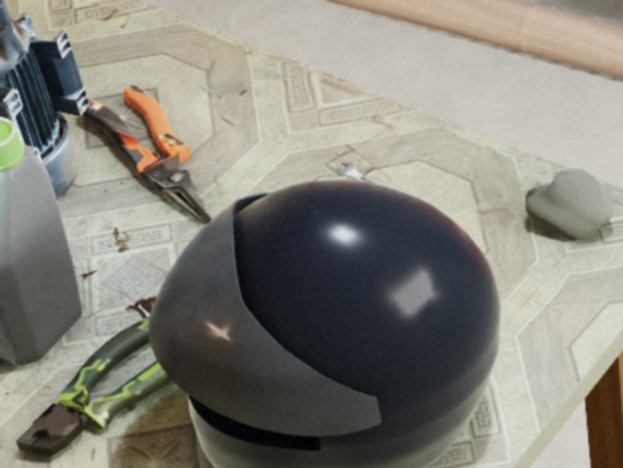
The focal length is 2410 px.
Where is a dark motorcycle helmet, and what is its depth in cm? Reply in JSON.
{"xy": [373, 368], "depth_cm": 204.0}
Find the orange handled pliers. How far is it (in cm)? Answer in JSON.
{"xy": [122, 136], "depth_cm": 253.7}
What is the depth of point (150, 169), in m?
2.508
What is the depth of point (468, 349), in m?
2.084
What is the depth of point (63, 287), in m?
2.335
